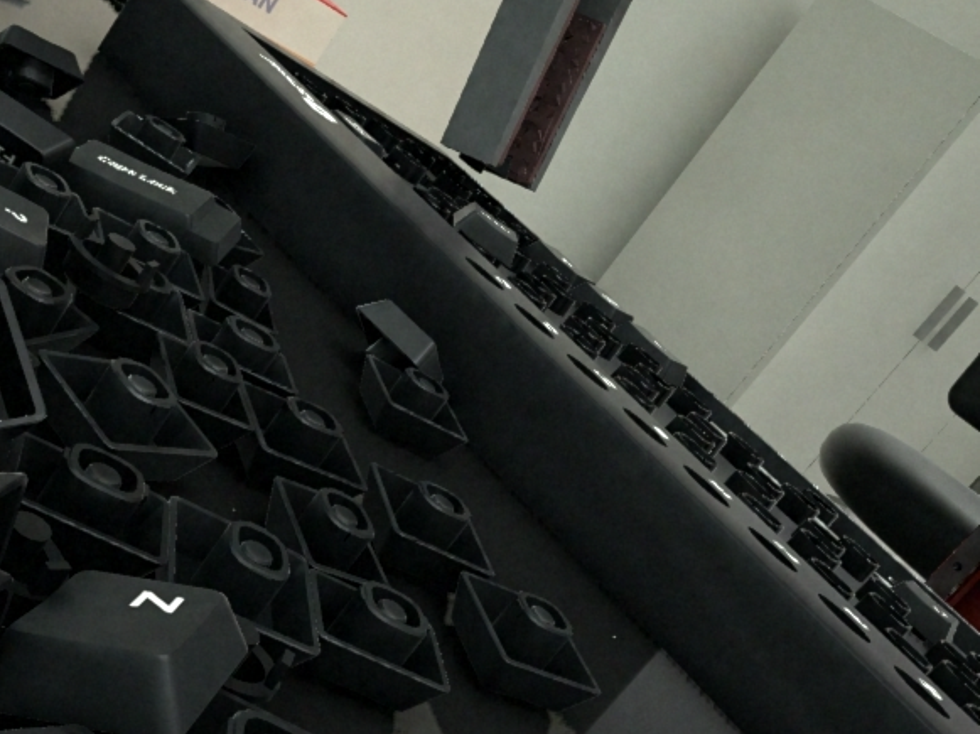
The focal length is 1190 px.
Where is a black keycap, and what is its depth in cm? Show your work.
Position in the image: (39, 78)
Edges: (18, 94), (45, 40)
Apparent size = √((45 - 18)² + (94 - 40)²) = 60 px
Real size ≈ 1.2 cm
Depth = focal length · real size / apparent size = 1190 · 1.2 / 60 = 23.8 cm
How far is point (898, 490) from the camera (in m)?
1.199
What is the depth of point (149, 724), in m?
0.093
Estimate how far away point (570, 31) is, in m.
0.368
